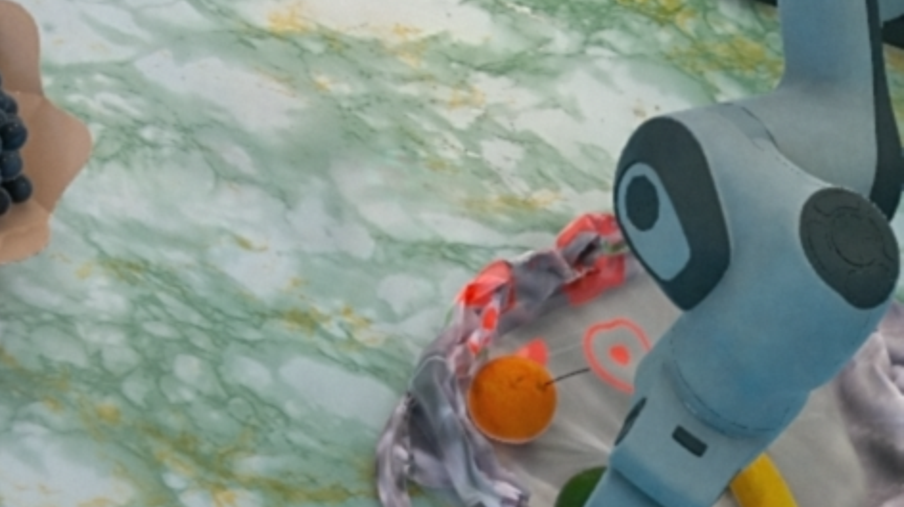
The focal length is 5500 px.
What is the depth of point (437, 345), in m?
3.276
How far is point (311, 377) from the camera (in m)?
3.281
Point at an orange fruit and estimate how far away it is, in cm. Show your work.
Location: (516, 395)
Opposite edges: (518, 443), (531, 359)
Apparent span = √((531 - 518)² + (443 - 359)²) = 85 px
True span ≈ 5.1 cm
Distance = focal length · true span / apparent span = 5500 · 5.1 / 85 = 330.0 cm
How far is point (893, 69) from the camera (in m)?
3.648
